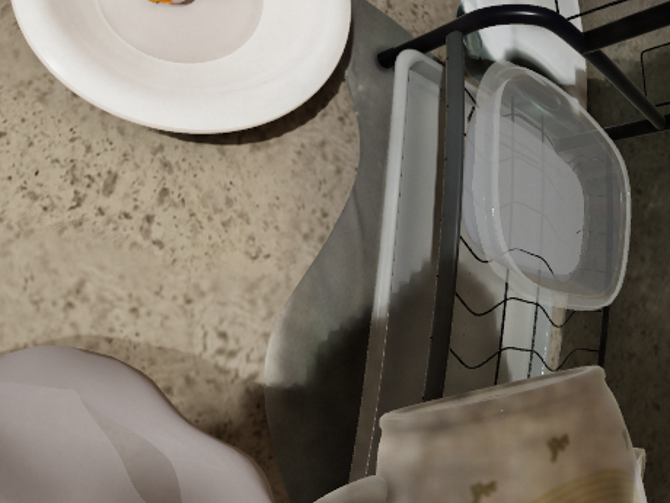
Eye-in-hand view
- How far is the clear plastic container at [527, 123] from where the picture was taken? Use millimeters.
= 362
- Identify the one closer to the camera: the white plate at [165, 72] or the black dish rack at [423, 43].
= white plate
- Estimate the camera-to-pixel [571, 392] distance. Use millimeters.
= 122
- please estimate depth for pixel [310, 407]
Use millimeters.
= 326
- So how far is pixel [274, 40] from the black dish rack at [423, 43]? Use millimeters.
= 109
